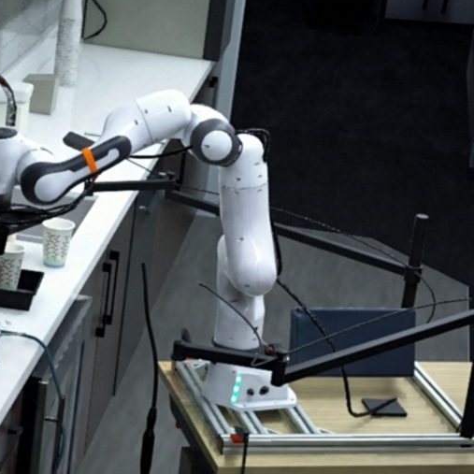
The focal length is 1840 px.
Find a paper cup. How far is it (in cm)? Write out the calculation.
Pixel: (60, 238)
Edge pixels: (48, 267), (60, 218)
Size in pixels = sqrt((60 - 48)^2 + (267 - 218)^2) = 50 px
Actual size ≈ 13.5 cm
Distance from the camera = focal length * actual size / size in pixels = 1840 * 13.5 / 50 = 496.8 cm
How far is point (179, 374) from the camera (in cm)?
451.2
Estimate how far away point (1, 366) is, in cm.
416.3
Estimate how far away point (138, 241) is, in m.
5.984
